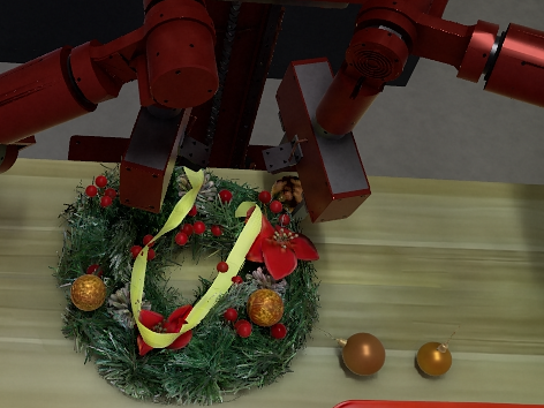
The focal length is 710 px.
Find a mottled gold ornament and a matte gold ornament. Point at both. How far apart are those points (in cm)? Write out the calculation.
Mottled gold ornament: at (265, 306), depth ~ 75.0 cm
Matte gold ornament: at (436, 360), depth ~ 78.9 cm
Offset in the image plane ~ 20.4 cm
Depth offset = 78.9 - 75.0 = 3.9 cm
Straight-line distance = sqrt(offset in the image plane**2 + depth offset**2) = sqrt(20.4**2 + 3.9**2) = 20.8 cm
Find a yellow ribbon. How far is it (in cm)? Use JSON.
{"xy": [234, 265], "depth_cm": 80.7}
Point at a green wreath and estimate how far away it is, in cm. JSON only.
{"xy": [130, 229], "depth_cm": 81.0}
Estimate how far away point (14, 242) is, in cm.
86.6
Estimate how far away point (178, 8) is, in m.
0.551
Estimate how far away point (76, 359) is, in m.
0.789
